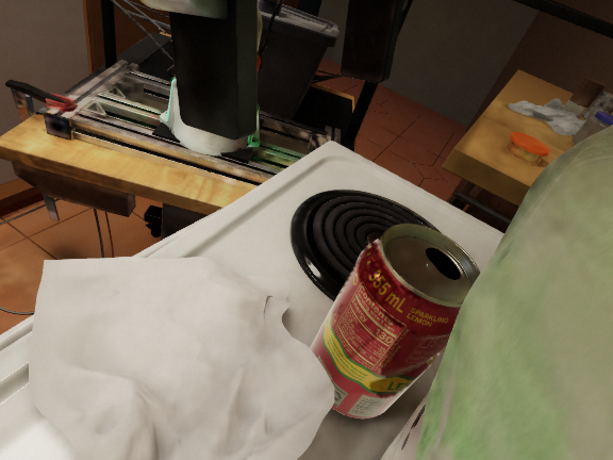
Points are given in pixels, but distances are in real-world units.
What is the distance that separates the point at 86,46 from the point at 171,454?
5.031 feet

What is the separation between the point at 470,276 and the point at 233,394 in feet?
0.470

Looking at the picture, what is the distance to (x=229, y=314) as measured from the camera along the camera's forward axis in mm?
247

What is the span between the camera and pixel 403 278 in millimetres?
177

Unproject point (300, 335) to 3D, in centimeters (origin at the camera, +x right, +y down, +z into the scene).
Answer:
(-0.4, 7.9, 27.6)

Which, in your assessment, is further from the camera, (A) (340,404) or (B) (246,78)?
(A) (340,404)

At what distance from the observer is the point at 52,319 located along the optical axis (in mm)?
222

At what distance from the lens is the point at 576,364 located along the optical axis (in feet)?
0.180

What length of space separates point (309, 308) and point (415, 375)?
11.1cm

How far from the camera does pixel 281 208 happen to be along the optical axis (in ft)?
1.257

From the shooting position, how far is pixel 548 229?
81mm

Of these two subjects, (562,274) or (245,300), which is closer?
(562,274)

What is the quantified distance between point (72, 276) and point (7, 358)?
0.060 meters

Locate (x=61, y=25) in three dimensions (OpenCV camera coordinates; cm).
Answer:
(-79.5, -66.5, 120.4)

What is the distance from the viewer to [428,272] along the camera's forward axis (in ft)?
0.609

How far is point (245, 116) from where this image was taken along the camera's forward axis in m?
0.090

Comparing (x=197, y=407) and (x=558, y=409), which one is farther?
(x=197, y=407)
